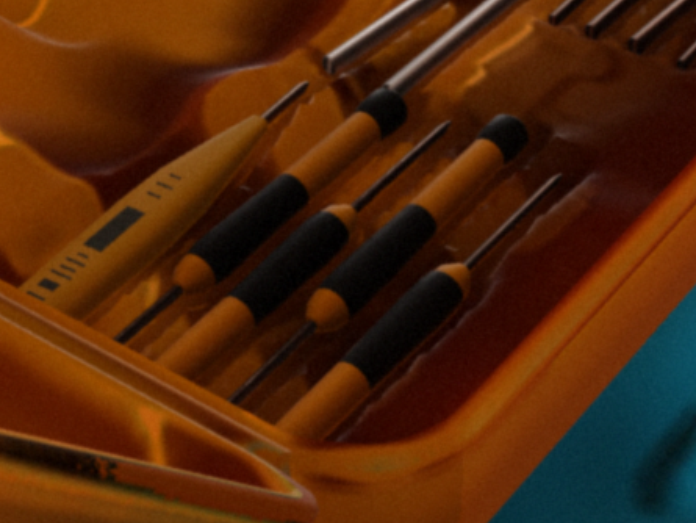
What's the z-distance of the small precision screwdriver at (x=337, y=290) from the camera? A rough figure will do. Don't use digits.
forty-four centimetres
Given 18 centimetres, is the yellow voltage tester at (x=68, y=285) nearer the camera than that?
no
I'd like the distance from the camera to the spot at pixel (x=418, y=188). A rough figure will do. Don't use digits.
forty-eight centimetres
